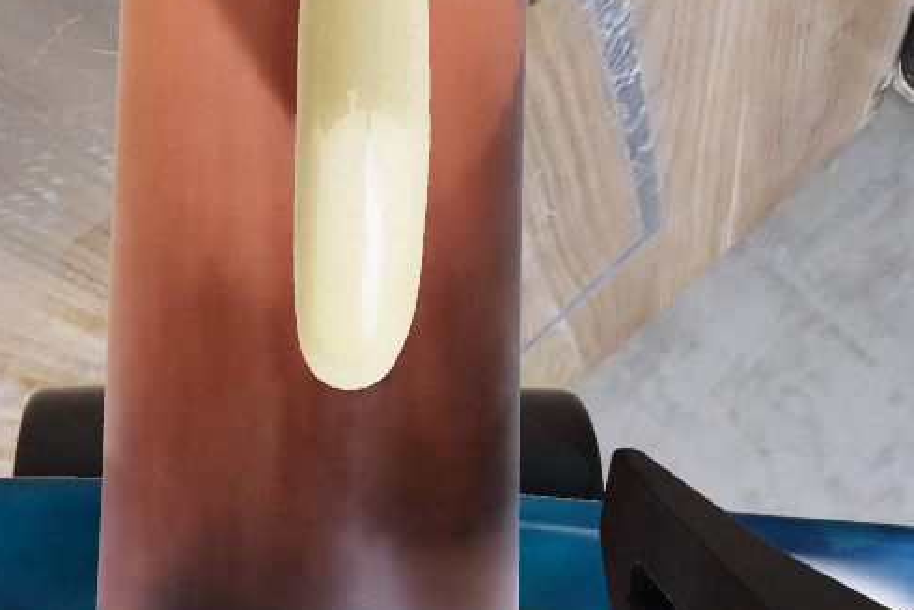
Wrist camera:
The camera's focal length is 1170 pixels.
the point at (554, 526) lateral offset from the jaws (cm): 4.9 to the right
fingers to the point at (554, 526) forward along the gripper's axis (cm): 4.3
